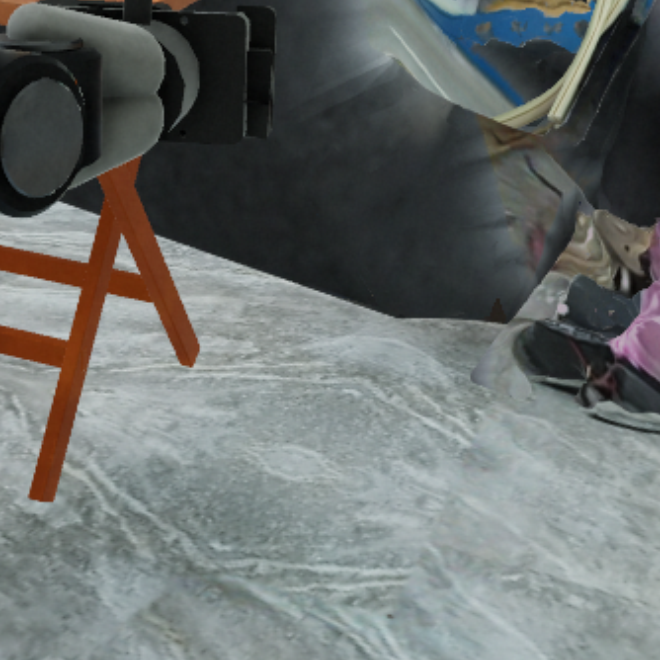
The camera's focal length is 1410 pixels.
need distance the point at (x=135, y=125) to the point at (x=38, y=50)
I need it in meters. Answer in JSON.
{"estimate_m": 0.068}

Can you tell how much farther the camera is from the point at (x=135, y=125) than from the point at (x=24, y=127)? I need it in meters. Answer in JSON.
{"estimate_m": 0.110}

What's the depth of the point at (x=101, y=68) in this frame? I need it in meters. Answer in JSON.
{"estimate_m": 0.600}

What's the 3D distance the point at (x=28, y=46) to the point at (x=93, y=129)? I need it in meters. Answer in JSON.
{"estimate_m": 0.046}

What distance separates the point at (x=38, y=50) from the camera? I need it in meters. Answer in JSON.
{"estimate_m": 0.576}

